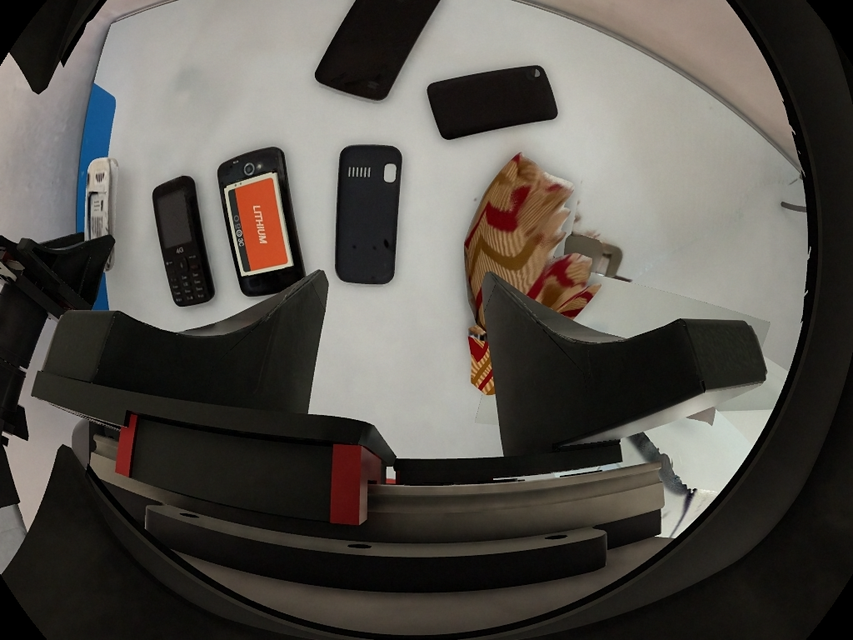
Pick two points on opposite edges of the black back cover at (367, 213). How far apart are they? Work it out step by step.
Physical span ≈ 5.3 cm
Opposite edges: (336, 211), (398, 216)
Span in the image = √((398 - 336)² + (216 - 211)²) = 62 px
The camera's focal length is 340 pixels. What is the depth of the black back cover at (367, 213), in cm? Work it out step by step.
Depth = focal length · physical span / span in the image = 340 · 5.3 / 62 = 29.1 cm
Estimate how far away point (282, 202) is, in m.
0.263
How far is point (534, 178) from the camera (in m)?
0.252
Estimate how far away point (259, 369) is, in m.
0.085
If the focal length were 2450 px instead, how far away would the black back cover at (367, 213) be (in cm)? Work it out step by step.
Depth = focal length · physical span / span in the image = 2450 · 5.3 / 62 = 209.4 cm
